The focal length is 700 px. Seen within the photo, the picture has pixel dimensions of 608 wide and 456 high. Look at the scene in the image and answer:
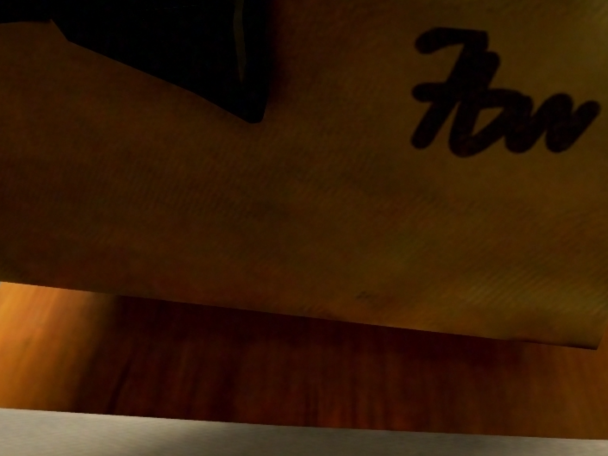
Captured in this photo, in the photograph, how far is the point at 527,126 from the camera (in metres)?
0.23

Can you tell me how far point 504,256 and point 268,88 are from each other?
0.367ft

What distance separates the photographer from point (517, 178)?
0.805 feet

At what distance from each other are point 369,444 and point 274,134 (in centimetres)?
13.3

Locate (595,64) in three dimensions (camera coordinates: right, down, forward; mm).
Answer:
(89, -50, 215)

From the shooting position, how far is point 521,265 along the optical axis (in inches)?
10.64

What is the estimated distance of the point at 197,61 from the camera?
0.18 m

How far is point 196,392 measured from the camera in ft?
1.22

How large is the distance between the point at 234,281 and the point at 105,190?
6.5cm

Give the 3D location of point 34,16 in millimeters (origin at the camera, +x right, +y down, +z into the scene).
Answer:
(-61, -48, 161)

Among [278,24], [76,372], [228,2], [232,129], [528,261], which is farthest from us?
[76,372]

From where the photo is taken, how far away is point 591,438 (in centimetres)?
34.8

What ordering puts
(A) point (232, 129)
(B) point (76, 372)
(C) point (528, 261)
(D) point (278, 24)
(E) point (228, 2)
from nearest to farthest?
(E) point (228, 2)
(D) point (278, 24)
(A) point (232, 129)
(C) point (528, 261)
(B) point (76, 372)

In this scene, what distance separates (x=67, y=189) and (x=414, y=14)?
0.495 feet

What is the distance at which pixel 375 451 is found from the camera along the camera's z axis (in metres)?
0.14

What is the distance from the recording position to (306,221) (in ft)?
0.89

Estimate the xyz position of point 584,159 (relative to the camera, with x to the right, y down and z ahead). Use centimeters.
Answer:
(9.5, -2.3, 23.7)

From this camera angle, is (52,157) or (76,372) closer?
(52,157)

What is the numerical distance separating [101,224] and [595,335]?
0.21 metres

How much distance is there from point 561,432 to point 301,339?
5.77 inches

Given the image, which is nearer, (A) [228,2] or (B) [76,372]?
(A) [228,2]

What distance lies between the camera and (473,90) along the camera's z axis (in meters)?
0.23

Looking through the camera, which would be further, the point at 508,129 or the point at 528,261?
the point at 528,261
